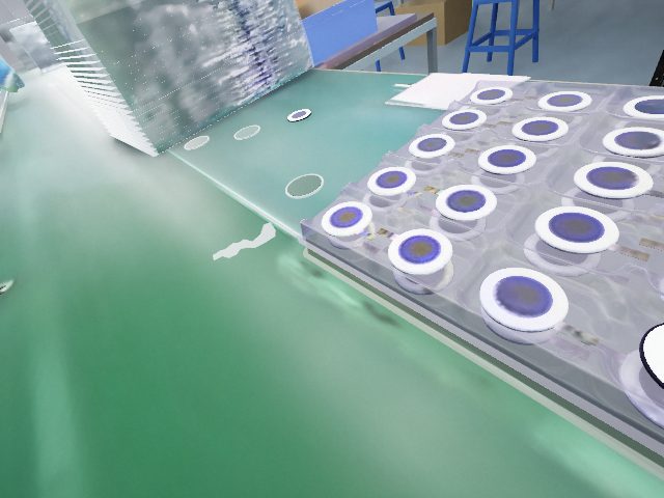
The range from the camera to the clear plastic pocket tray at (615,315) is six inches.
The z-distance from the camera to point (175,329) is eleven inches.
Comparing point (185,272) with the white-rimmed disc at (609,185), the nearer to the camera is the white-rimmed disc at (609,185).
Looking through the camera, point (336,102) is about twenty-two inches away.
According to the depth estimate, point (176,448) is eight inches from the camera.
